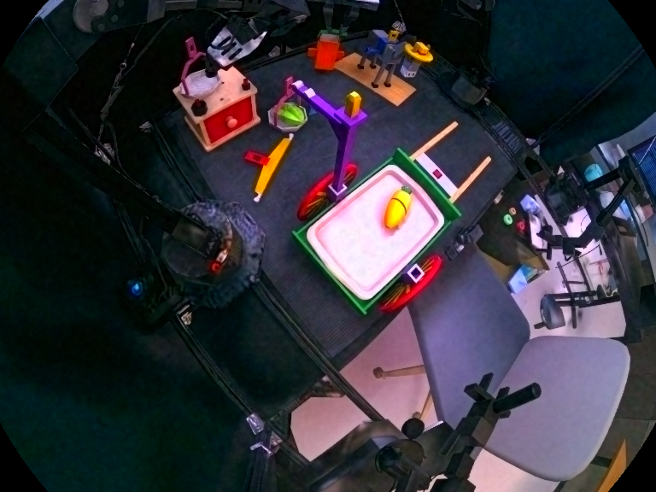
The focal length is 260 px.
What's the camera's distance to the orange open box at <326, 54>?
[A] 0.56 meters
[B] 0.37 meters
A
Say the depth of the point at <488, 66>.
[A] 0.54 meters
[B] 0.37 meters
A
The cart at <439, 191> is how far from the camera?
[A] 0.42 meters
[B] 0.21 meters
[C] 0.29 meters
A
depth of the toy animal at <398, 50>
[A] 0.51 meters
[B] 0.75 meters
A
